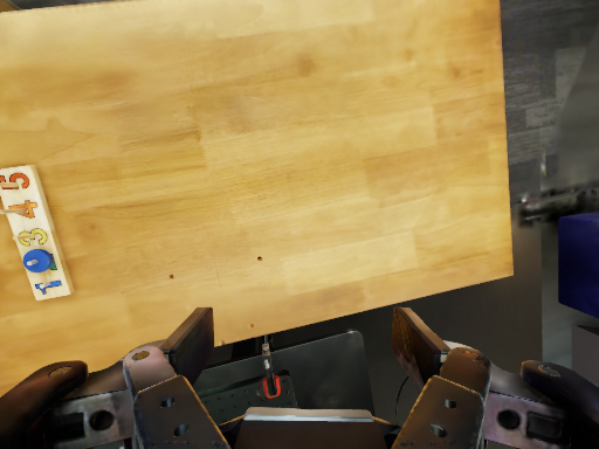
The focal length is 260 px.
Question: depth of point (297, 110)
Answer: Around 0.462 meters

Question: Need depth of point (176, 324) from the camera.
Answer: Around 0.487 meters

Question: In the actual world, the wooden board located at (54, 282) is how far from point (335, 102)?
Answer: Around 0.566 meters

Question: If I'm looking through this camera, how far away is the wooden board located at (54, 282)?
Answer: Around 0.438 meters

Question: Okay, point (500, 200) versus point (236, 137): which one's closer to the camera?
Answer: Point (236, 137)

